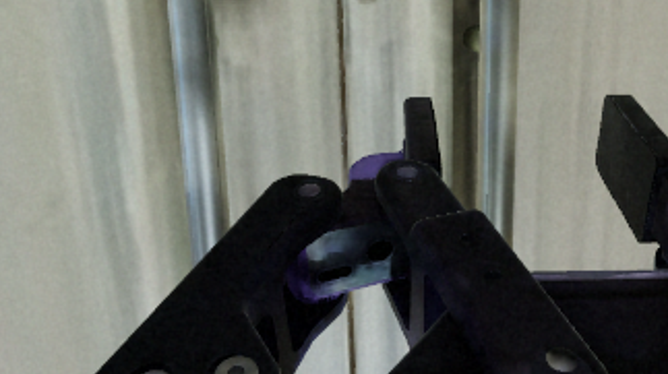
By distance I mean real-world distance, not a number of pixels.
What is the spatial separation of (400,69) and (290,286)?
0.111 m

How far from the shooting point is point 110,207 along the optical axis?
8.68 inches

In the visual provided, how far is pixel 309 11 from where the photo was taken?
8.18 inches

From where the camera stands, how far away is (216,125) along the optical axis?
18.7cm

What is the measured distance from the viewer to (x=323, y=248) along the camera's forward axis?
0.119 meters

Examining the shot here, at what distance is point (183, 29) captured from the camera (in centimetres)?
17.7

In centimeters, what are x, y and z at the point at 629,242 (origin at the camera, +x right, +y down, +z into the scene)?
(11.5, 2.2, 24.1)

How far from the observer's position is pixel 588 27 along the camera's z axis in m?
0.217

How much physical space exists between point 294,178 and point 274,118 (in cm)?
9.8

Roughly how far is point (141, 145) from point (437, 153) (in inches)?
4.62

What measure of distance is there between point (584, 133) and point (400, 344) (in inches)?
4.09

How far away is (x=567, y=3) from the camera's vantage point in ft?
0.702

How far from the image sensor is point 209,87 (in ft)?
0.600

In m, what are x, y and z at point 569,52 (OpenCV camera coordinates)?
(0.083, -0.047, 0.219)

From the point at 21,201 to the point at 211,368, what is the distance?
0.521ft

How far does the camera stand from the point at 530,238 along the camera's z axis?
0.777 ft

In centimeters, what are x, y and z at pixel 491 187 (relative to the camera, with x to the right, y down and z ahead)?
(4.9, 0.0, 19.8)

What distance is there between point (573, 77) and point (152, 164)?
14.7 centimetres
